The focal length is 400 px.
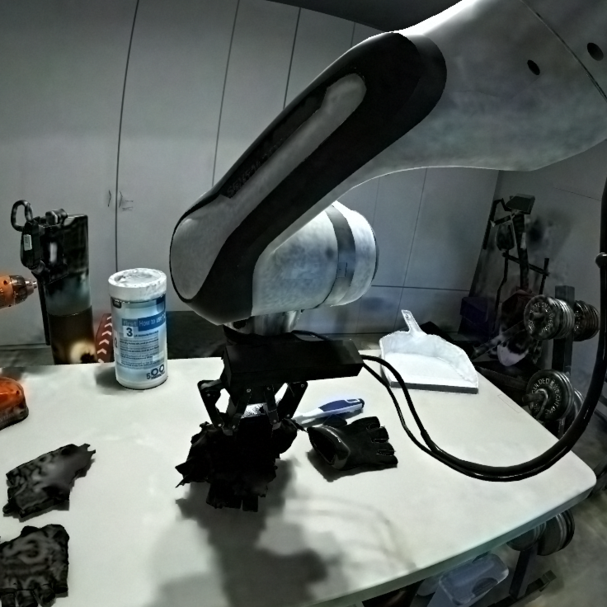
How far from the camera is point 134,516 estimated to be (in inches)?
17.42

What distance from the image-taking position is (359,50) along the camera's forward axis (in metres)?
0.171

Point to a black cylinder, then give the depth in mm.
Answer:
(47, 260), 661 mm

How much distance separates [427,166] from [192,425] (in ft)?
1.938

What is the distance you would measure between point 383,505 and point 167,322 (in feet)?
5.181

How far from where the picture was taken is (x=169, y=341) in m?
1.691

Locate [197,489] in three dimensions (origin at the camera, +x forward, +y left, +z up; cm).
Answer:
(51.1, 15.4, -26.1)

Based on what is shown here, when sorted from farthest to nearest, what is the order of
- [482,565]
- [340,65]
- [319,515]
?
[482,565] > [319,515] > [340,65]

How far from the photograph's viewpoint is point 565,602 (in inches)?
40.97

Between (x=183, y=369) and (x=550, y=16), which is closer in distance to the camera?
(x=550, y=16)

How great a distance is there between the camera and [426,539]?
467 millimetres

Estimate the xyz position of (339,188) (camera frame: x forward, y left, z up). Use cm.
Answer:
(20.5, -1.9, 6.1)

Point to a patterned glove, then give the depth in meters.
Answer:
(30, 565), 0.316 meters

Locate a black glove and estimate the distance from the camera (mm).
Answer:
(355, 439), 636 mm

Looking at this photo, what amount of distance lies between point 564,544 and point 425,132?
4.847 ft

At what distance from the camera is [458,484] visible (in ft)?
1.904

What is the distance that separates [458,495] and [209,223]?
0.561m

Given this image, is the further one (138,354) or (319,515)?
(138,354)

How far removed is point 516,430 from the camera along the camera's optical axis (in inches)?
29.50

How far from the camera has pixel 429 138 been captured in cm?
17.3
